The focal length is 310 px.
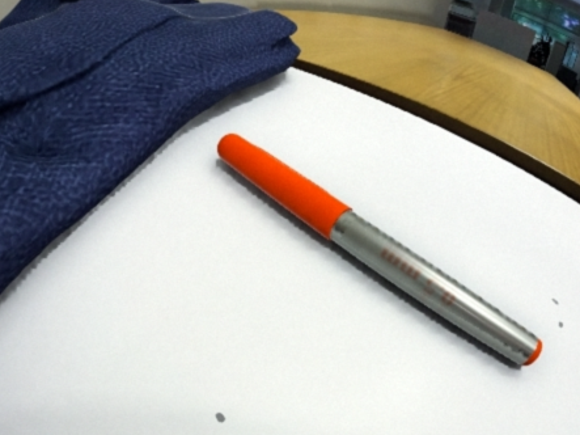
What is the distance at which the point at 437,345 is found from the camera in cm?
7.7

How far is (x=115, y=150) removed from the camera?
10.6 centimetres

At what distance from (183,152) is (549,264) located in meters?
0.174

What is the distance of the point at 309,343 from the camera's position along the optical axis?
0.077m

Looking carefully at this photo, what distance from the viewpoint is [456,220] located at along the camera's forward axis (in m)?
0.121

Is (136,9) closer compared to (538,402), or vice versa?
(538,402)

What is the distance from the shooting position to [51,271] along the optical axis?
0.079 metres

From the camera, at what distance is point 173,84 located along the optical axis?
0.433 feet

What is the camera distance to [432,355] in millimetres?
75

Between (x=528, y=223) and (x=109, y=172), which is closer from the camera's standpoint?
(x=109, y=172)

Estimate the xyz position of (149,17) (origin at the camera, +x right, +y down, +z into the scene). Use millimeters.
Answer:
(-84, -112, 143)

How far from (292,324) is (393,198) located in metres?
0.074

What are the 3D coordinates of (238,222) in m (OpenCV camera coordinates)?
(-0.018, 0.002, 0.108)

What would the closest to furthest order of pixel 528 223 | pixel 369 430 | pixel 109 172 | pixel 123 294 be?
pixel 369 430, pixel 123 294, pixel 109 172, pixel 528 223

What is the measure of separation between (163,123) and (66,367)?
4.05 inches

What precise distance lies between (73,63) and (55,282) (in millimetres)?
96

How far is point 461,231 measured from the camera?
116 millimetres

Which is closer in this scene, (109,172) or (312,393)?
(312,393)

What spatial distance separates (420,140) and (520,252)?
0.095 m

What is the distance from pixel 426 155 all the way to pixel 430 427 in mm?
142

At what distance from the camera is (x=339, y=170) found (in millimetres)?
139

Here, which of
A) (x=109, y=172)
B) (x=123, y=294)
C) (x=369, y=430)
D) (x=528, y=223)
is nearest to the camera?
(x=369, y=430)

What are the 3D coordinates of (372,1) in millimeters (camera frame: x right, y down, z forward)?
(314, -853, 1007)
